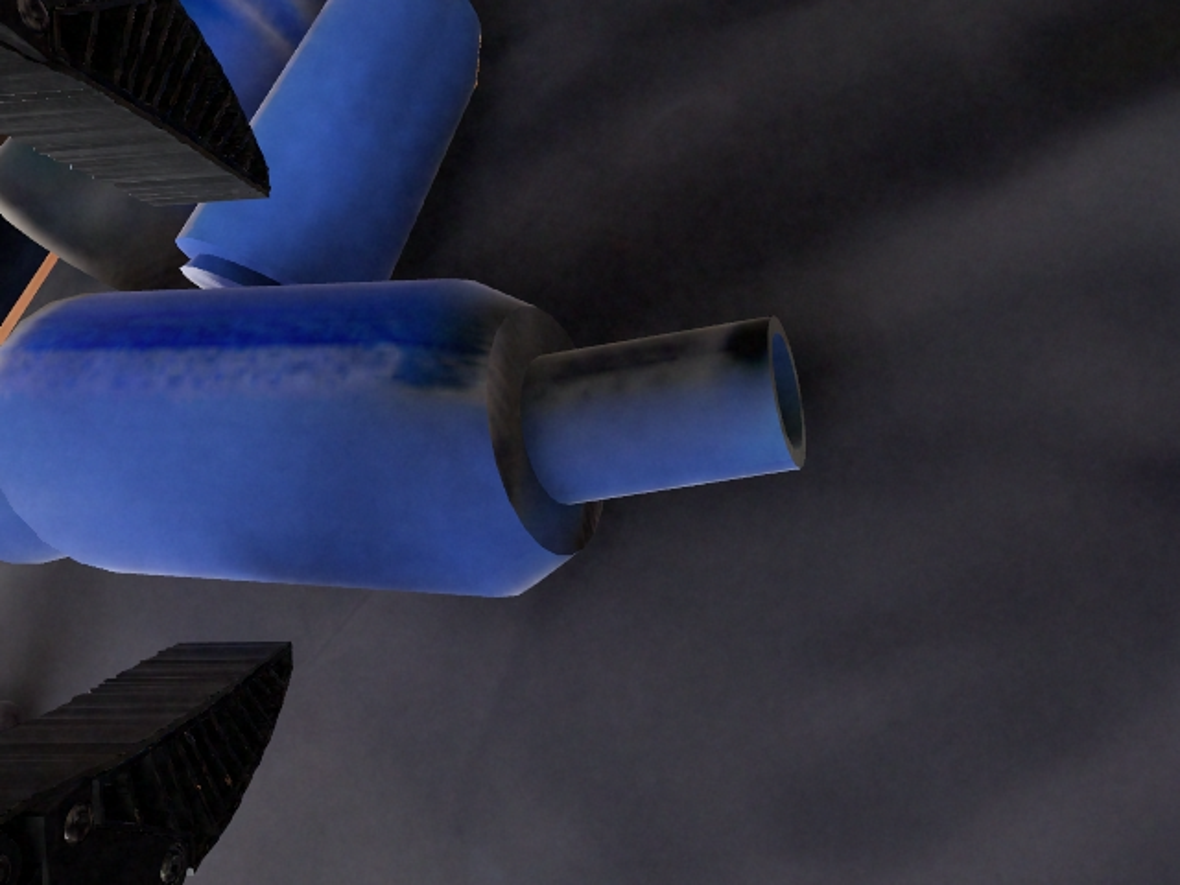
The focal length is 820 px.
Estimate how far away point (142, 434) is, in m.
0.173
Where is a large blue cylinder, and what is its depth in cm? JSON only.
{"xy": [471, 412], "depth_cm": 14.5}
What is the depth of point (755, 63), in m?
0.197
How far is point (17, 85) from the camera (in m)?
0.116
